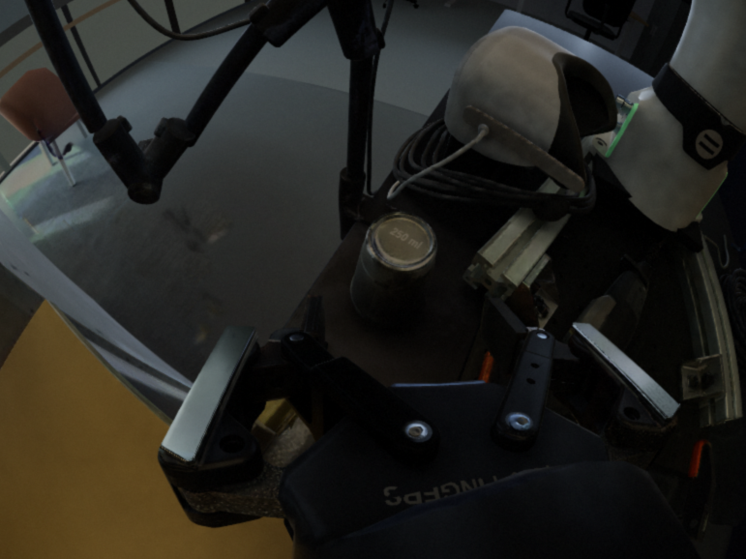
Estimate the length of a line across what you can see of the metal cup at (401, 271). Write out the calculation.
True size ≈ 5.2 cm
Edge pixels: (358, 260), (431, 279)
Size in the image = √((431 − 358)² + (279 − 260)²) = 75 px
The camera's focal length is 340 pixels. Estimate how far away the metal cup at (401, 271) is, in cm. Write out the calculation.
Distance from the camera = focal length × true size ÷ size in the image = 340 × 5.2 ÷ 75 = 23.6 cm
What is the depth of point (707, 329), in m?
0.209
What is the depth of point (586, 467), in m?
0.032
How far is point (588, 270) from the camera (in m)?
0.281
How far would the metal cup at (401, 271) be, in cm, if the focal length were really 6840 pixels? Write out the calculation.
Distance from the camera = focal length × true size ÷ size in the image = 6840 × 5.2 ÷ 75 = 474.2 cm
